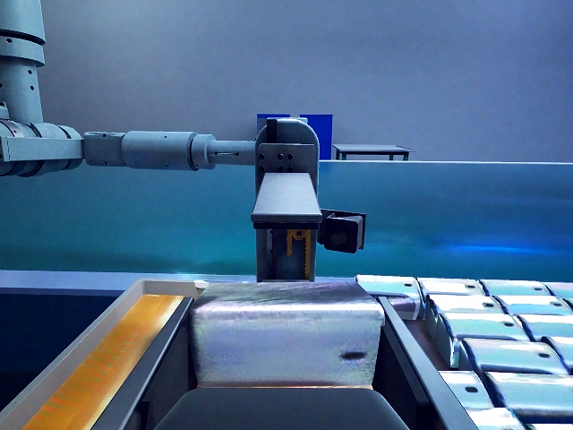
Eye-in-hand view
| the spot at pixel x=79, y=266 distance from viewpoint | 52 cm |
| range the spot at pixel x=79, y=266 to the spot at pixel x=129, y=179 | 86 cm |
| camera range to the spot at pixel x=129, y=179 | 131 cm |
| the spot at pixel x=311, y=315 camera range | 11 cm |
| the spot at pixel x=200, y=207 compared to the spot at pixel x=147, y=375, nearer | the spot at pixel x=147, y=375 |
